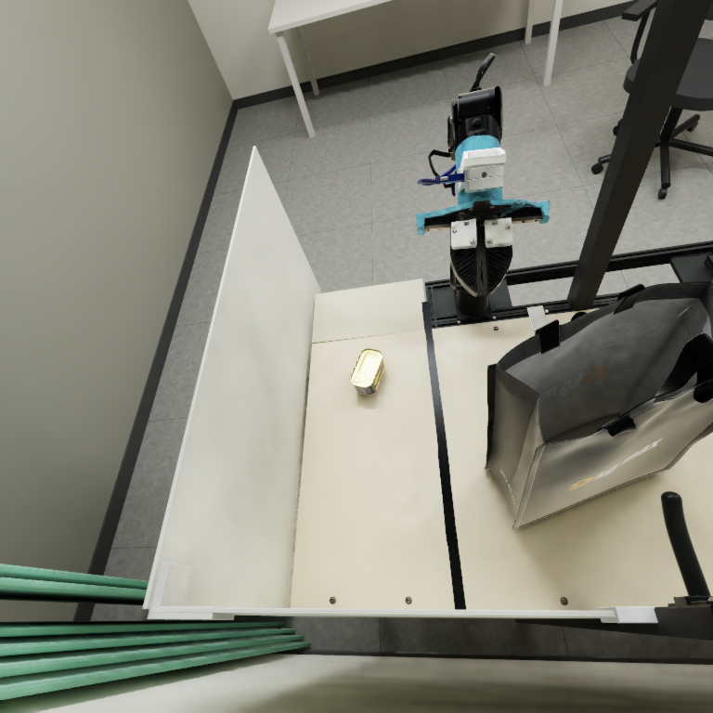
What's the range from the camera to the spot at pixel x=628, y=611, in mm? Answer: Approx. 353 mm
Can you tell me whether the spot at pixel x=102, y=385 or the gray bag seen at x=588, y=374 is closer to the camera? Answer: The gray bag seen at x=588, y=374
What's the distance from my viewpoint to the rectangular tin seen at x=369, y=375, in mm? Answer: Approx. 949 mm
Between the spot at pixel x=407, y=313 and the spot at pixel x=525, y=689, which is nearer the lens? Answer: The spot at pixel x=525, y=689
How much extra depth does the spot at pixel x=392, y=326 have over the spot at pixel x=688, y=612, in mm? Answer: Approx. 769 mm
